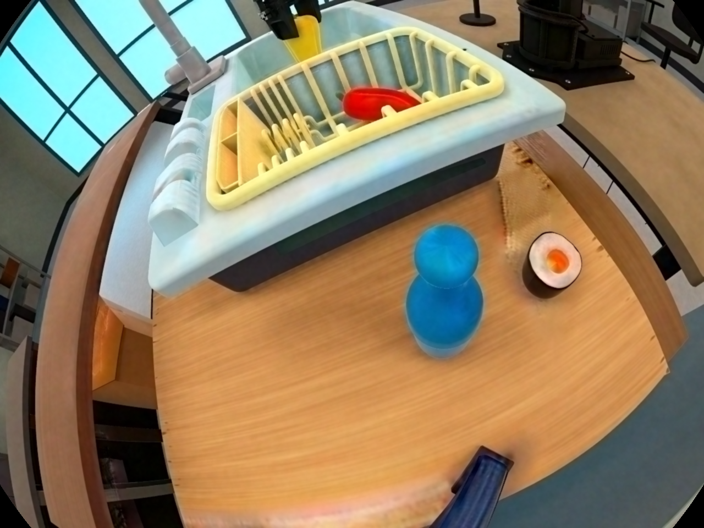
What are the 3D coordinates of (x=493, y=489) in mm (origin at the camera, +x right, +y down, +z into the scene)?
(70, 111, 98)

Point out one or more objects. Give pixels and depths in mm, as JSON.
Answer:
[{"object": "blue bottle", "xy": [451, 312], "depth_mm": 92}, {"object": "toy faucet", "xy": [192, 64], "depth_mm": 243}, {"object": "yellow dish rack", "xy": [245, 158], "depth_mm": 154}]

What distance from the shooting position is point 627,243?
0.152 metres

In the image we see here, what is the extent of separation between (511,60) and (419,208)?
32.8 centimetres

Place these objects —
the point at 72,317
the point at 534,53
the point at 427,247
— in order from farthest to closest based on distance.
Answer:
the point at 534,53 > the point at 72,317 > the point at 427,247

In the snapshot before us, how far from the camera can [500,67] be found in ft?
0.447

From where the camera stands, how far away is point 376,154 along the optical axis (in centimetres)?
12.5

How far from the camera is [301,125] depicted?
0.175 m

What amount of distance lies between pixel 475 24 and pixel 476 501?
0.660 metres

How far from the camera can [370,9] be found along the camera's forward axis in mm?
253

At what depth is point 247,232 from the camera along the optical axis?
127 mm

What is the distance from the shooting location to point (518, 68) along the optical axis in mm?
286

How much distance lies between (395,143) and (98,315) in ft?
3.439

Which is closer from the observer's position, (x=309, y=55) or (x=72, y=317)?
(x=72, y=317)

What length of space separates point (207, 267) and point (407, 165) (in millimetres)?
108

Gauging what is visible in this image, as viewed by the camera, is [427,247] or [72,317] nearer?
[427,247]

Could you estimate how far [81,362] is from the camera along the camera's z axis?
0.143 m

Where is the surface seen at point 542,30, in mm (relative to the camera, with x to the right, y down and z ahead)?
(245, -301, 221)
